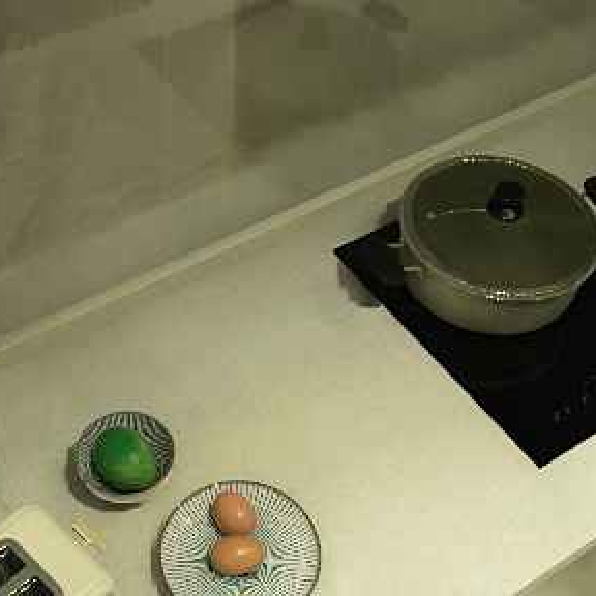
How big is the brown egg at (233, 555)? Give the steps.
Actual span ≈ 5.7 cm
Edges: (213, 566), (260, 542)
Apparent span = √((260 - 213)² + (566 - 542)²) = 53 px
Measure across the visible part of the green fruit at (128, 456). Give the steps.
Actual span ≈ 5.9 cm
Edges: (107, 478), (144, 441)
Apparent span = √((144 - 107)² + (478 - 441)²) = 52 px
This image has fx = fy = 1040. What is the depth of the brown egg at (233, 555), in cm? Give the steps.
Distance = focal length · actual span / apparent span = 1040 · 5.7 / 53 = 111.8 cm
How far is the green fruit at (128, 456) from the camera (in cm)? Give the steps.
Distance = focal length · actual span / apparent span = 1040 · 5.9 / 52 = 118.0 cm
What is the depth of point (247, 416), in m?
1.304
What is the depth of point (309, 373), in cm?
135.2
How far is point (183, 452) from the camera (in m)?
1.267
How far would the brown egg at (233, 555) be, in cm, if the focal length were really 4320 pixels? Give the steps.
Distance = focal length · actual span / apparent span = 4320 · 5.7 / 53 = 464.6 cm
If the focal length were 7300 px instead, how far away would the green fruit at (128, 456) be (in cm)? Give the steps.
Distance = focal length · actual span / apparent span = 7300 · 5.9 / 52 = 828.3 cm
